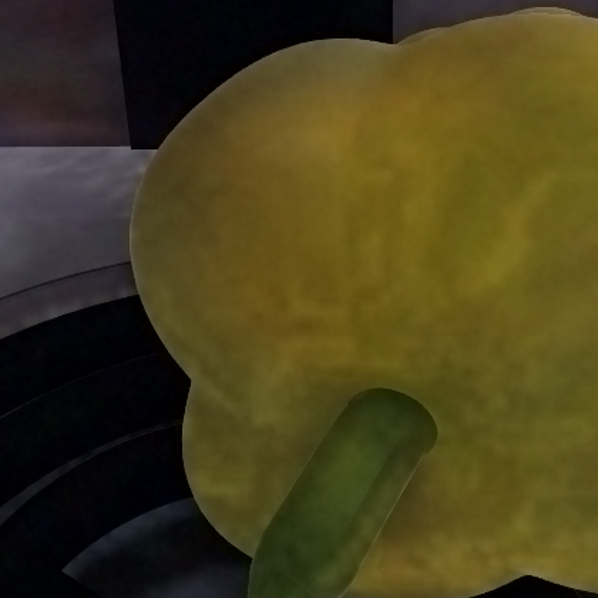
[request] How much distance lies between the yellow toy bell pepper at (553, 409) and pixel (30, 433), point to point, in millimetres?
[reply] 61 millimetres
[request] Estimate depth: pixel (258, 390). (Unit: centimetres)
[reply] 6.5 centimetres
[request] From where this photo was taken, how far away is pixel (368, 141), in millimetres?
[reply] 60 millimetres
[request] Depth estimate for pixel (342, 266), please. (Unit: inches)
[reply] 2.4 inches
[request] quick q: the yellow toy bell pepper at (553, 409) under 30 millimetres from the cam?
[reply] No
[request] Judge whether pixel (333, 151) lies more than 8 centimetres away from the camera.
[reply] No
